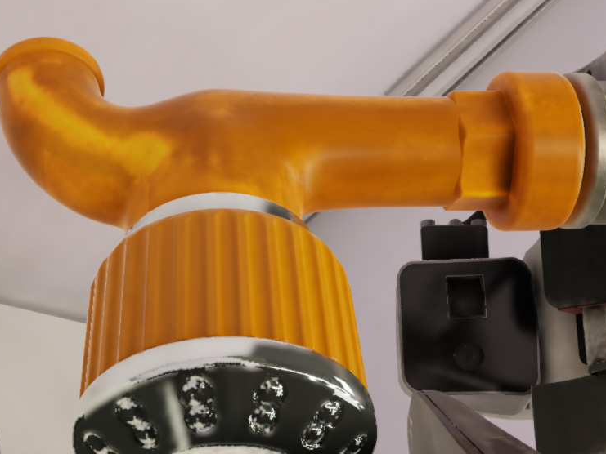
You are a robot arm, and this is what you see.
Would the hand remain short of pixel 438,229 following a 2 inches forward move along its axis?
yep
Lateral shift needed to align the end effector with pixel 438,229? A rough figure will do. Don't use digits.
three inches to the right
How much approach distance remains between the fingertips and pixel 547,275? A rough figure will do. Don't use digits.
four inches
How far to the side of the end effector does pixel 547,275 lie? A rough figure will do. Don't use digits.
four inches to the right
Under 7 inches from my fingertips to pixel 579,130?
yep
